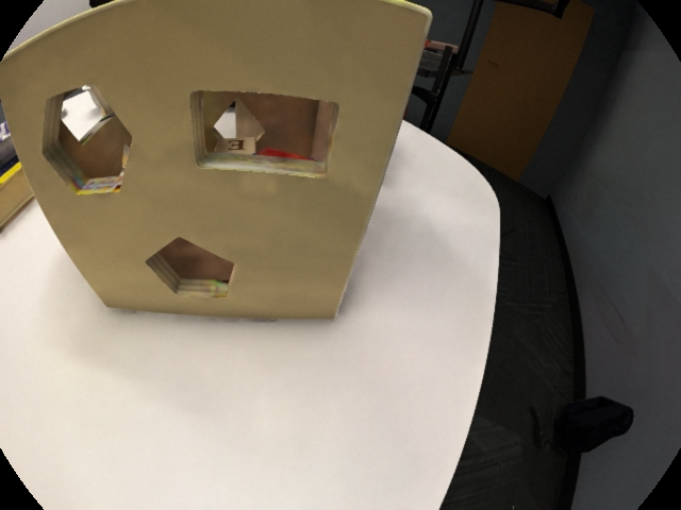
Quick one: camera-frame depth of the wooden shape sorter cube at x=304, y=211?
8.6 centimeters
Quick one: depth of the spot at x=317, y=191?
8.1 centimeters
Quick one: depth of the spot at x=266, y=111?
17.3 centimeters
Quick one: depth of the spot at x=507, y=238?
158.2 centimeters
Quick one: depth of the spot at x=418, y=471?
9.5 centimeters
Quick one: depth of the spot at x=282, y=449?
9.5 centimeters
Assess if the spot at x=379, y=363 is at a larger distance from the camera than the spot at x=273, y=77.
yes
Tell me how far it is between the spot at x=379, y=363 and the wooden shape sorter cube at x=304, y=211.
9.1 centimeters
